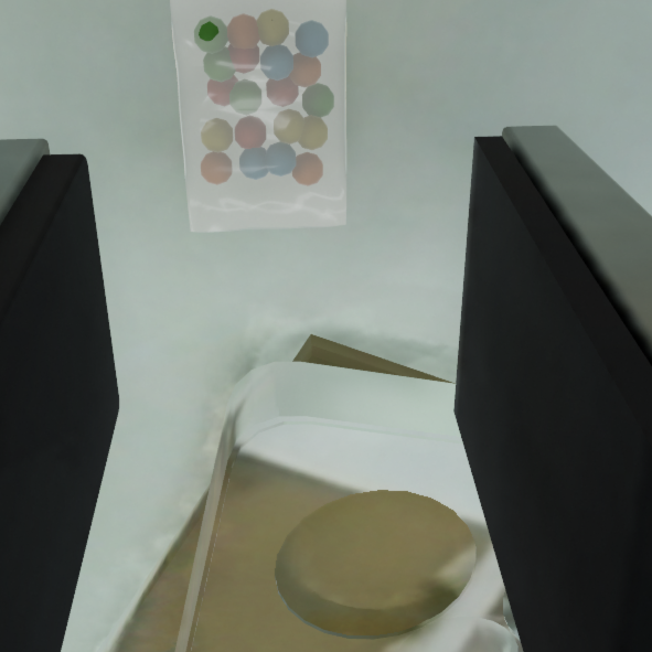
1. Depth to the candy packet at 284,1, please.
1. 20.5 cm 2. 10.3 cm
2
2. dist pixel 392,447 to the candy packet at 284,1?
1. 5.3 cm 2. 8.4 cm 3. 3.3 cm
1
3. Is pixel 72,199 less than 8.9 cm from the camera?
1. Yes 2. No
1
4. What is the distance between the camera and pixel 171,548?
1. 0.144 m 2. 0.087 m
1
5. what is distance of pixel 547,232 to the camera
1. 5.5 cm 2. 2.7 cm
1
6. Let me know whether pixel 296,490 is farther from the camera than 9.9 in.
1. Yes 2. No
2
